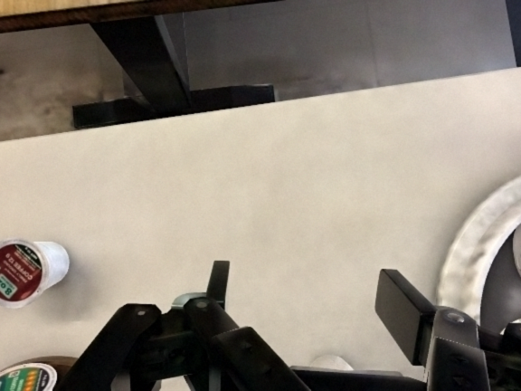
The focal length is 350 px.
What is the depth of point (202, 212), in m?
0.294
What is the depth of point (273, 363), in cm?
8.2
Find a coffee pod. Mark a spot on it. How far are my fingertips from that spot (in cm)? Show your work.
Where the fingertips would meet: pixel (299, 278), depth ≈ 16.6 cm
Coffee pod: pixel (14, 273), depth ≈ 24.9 cm
Ahead = object depth - fingertip depth = 24.9 - 16.6 = 8.3 cm
Right of the fingertips ≈ -18.6 cm
Down from the fingertips ≈ 1.7 cm
Straight-line distance = √(ahead² + right² + down²) = √(8.3² + (-18.6)² + 1.7²) = 20.4 cm
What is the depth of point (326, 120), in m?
0.295
